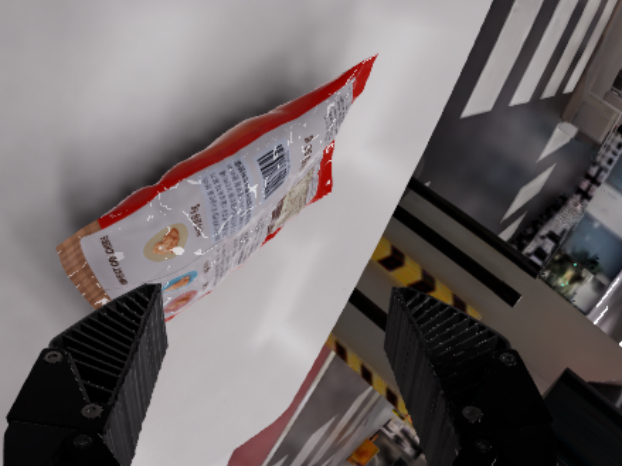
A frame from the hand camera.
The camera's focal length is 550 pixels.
> How far away from the viewer does the snack bag @ (118, 258) sit?
(1) 87 mm (2) 153 mm (3) 270 mm
3
> Is the spot at pixel (299, 228) in excess of 200 mm from the lens?
(1) No (2) Yes
2
> Need the farther of the spot at pixel (57, 23) and the spot at pixel (82, 258) from the camera.
(1) the spot at pixel (82, 258) (2) the spot at pixel (57, 23)
1
> whats closer to the camera the spot at pixel (13, 82) or the spot at pixel (478, 344)
(1) the spot at pixel (13, 82) (2) the spot at pixel (478, 344)
2
> Tell me: the spot at pixel (115, 356) or the spot at pixel (183, 306), which is nearer the camera?
(1) the spot at pixel (183, 306) (2) the spot at pixel (115, 356)
2
> Next, the distance between the snack bag @ (118, 258) and the spot at pixel (115, 356).
(1) 138 mm (2) 248 mm (3) 77 mm
1
